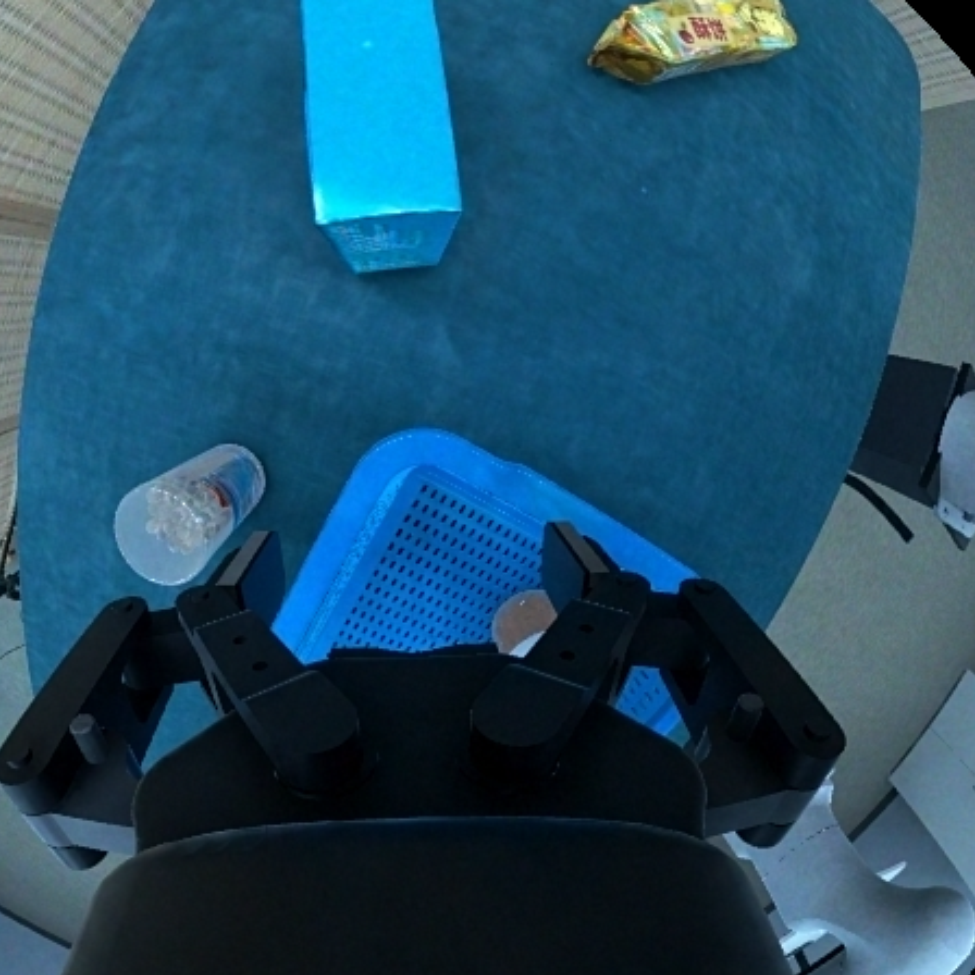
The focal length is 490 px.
**Give the depth of the basket @ (340, 549) relative to the camera.**
About 237 mm from the camera.

**Before grasping the basket @ (340, 549), should you move the gripper right? Reply YES or NO.**
NO

**How far away does the clear jar @ (240, 486) sit from the point where this was shot?**
Approximately 282 mm.

**Operator check: the clear jar @ (240, 486) left or right of TCP?**
My answer: left.

**The blue box @ (386, 183): how do the jaws need to move on all three axes to get there?**
9 mm left, 124 mm up and 46 mm forward to get there.

